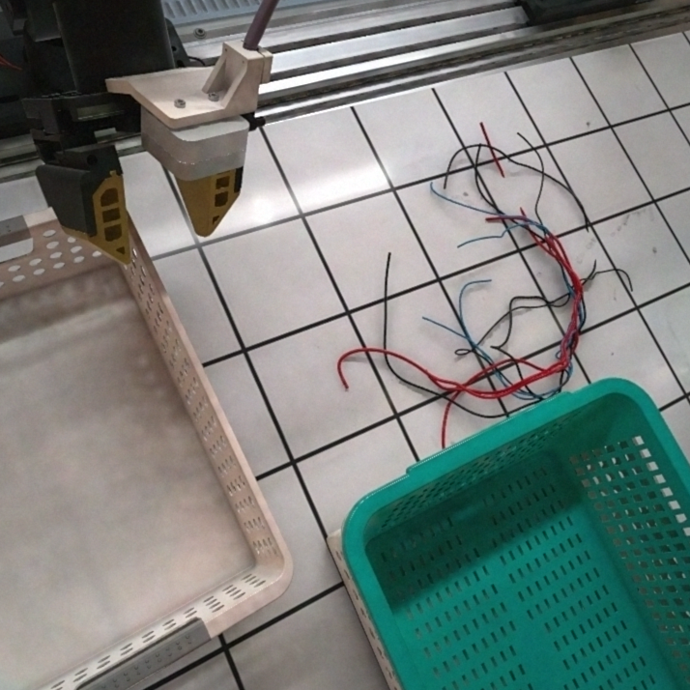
Is pixel (684, 401) out past 330 millimetres from the camera? Yes or no? yes
Compute the depth of the green basket seen at (420, 494) in camera coordinates. approx. 446 millimetres
What depth does the camera see pixel (495, 165) at? approx. 671 millimetres
Given pixel (74, 480) and pixel (543, 4), return the one closer to the camera. pixel (74, 480)
Give me the depth of pixel (520, 455). approx. 529 millimetres
From this vantage point, how far off is pixel (443, 630)? approx. 500 millimetres
In the actual world, the green basket seen at (420, 494) is how far from pixel (684, 401)? approx. 356 millimetres
